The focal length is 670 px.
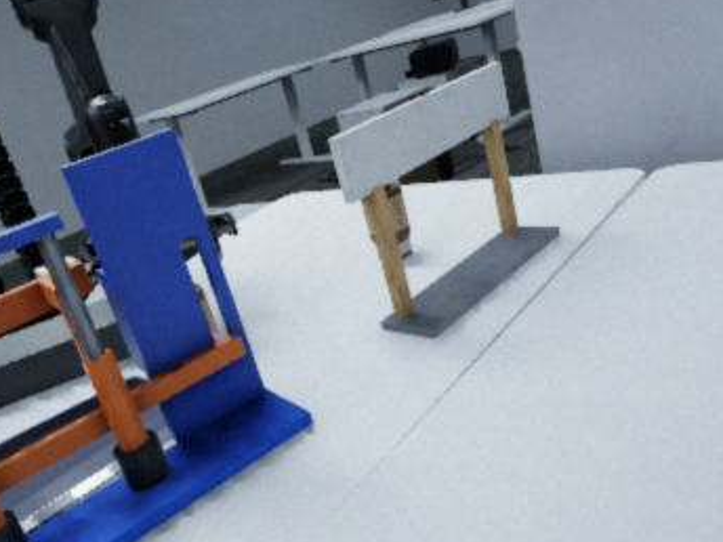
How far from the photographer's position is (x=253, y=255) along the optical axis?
0.915 m

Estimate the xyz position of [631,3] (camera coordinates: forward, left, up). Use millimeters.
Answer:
(813, -309, 310)

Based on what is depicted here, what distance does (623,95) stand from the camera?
2.834 feet

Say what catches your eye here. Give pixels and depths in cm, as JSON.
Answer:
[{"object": "board", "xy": [471, 110], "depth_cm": 65.2}]

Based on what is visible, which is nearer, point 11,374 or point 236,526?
point 236,526

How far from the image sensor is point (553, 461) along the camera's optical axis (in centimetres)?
40.1

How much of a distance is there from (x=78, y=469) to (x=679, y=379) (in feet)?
1.407

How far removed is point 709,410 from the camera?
412mm

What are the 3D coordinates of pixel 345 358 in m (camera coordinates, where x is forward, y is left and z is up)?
(0.576, 0.014, -0.075)

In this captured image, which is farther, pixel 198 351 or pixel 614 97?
pixel 614 97

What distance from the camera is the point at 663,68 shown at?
82.6 cm

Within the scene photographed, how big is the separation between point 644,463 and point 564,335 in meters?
0.154

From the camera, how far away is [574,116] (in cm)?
90.9

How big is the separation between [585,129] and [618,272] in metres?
0.364

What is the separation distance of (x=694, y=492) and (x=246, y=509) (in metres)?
0.251

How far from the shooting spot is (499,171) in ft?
2.273

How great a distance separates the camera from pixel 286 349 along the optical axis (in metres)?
0.619

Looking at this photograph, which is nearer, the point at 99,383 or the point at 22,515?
the point at 99,383
